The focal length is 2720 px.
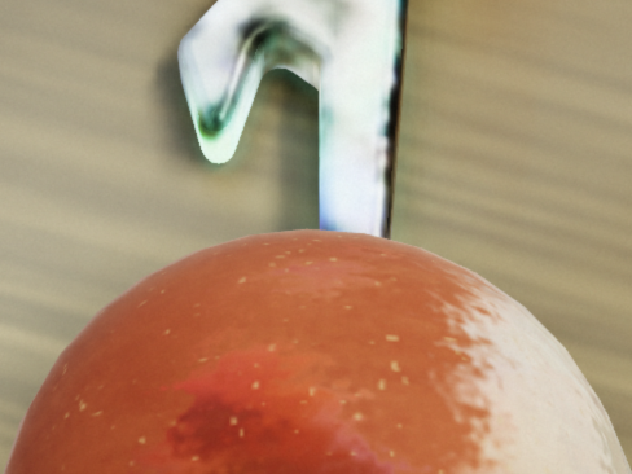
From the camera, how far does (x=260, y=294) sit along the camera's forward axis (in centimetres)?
32.2

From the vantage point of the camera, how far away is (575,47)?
423mm

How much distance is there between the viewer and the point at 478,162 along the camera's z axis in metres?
0.415

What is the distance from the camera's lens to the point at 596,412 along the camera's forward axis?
33.2 cm

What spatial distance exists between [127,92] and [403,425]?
0.128 metres

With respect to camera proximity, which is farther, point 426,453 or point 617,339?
point 617,339

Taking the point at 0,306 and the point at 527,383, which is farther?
the point at 0,306

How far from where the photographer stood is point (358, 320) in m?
0.317

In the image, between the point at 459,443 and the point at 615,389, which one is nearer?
the point at 459,443

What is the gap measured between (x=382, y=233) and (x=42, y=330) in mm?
54

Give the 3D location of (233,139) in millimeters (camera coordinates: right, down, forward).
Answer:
(-12, -15, 411)

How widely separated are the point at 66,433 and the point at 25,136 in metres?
0.105

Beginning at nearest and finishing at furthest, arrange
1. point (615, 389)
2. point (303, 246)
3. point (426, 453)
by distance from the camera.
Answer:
point (426, 453), point (303, 246), point (615, 389)

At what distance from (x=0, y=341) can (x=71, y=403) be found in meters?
0.081

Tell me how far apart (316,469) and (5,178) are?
0.125 metres

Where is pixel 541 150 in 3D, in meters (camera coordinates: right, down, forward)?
(0.035, -0.013, 0.416)

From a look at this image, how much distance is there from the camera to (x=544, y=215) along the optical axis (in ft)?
1.348

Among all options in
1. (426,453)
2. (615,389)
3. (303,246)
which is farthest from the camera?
(615,389)

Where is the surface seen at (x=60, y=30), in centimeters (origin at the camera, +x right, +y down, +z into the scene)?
(-4.0, -3.3, 42.8)

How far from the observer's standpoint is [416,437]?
30.9 centimetres

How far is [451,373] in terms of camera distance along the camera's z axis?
315 millimetres

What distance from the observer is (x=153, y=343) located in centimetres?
32.2

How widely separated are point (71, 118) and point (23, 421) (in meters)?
0.091
